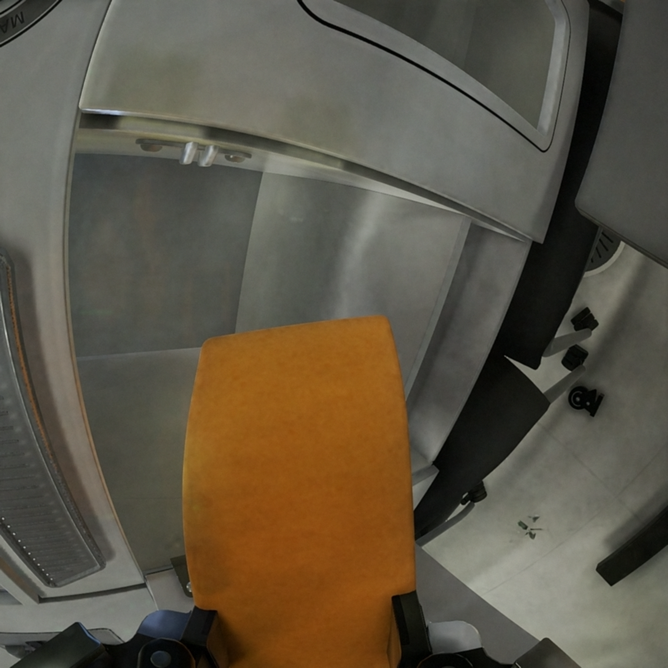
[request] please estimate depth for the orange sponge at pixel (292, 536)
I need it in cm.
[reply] 6
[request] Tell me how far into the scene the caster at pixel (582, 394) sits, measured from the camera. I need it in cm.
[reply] 57
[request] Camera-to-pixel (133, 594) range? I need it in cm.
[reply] 15
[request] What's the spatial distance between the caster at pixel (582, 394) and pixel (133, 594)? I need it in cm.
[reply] 78
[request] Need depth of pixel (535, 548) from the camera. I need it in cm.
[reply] 65
